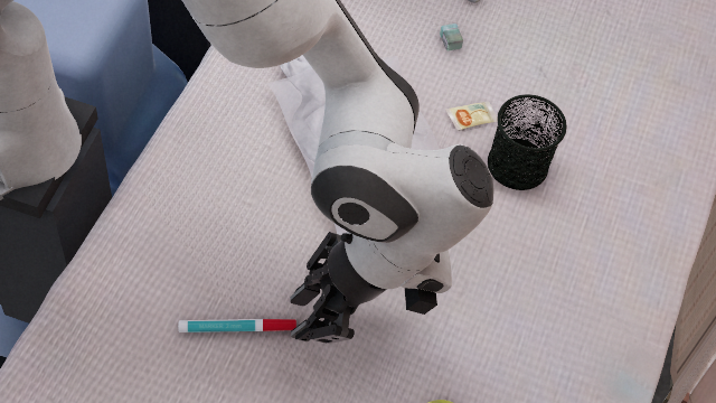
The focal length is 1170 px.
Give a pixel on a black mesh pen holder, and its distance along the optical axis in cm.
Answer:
(519, 171), 158.3 cm

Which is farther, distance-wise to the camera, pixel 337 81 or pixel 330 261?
pixel 330 261

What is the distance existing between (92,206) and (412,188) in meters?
0.646

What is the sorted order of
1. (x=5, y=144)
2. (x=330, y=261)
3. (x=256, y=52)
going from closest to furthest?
(x=256, y=52) → (x=330, y=261) → (x=5, y=144)

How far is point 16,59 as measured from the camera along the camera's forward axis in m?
1.316

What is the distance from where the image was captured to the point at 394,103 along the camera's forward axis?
47.58 inches

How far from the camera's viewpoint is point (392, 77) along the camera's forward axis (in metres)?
1.222

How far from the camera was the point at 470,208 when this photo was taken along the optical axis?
116.2 centimetres

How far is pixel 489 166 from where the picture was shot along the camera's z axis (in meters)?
1.586

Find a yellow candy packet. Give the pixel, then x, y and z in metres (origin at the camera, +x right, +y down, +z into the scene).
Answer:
(468, 113), at (0.152, -0.121, 1.624)

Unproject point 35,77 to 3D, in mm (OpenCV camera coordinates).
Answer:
(-375, -144, 1364)

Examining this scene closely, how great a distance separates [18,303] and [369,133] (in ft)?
2.747

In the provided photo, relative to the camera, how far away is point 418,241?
120.1 centimetres

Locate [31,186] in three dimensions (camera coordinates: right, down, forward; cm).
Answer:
(-41.3, -1.9, 148.8)

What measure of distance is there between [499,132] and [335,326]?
1.228 ft

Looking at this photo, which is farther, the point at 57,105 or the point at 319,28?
the point at 57,105

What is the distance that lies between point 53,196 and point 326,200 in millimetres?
502

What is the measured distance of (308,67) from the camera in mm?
1615

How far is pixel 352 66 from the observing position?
118.6 centimetres
